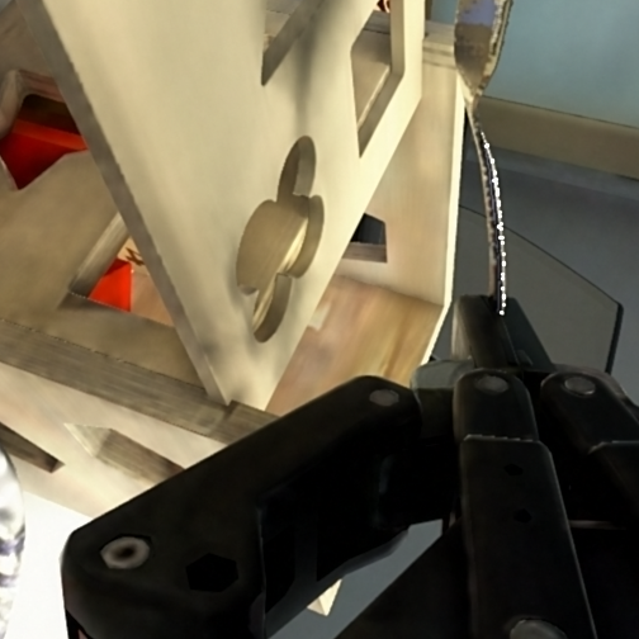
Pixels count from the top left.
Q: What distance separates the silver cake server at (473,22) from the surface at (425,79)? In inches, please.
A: About 4.0 inches
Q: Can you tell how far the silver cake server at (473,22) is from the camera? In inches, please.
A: About 5.3 inches
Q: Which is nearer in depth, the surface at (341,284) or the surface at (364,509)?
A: The surface at (364,509)
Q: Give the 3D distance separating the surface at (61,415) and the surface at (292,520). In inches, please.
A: About 4.2 inches
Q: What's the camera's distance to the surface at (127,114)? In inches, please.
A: About 4.1 inches
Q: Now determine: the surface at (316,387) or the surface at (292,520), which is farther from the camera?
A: The surface at (316,387)
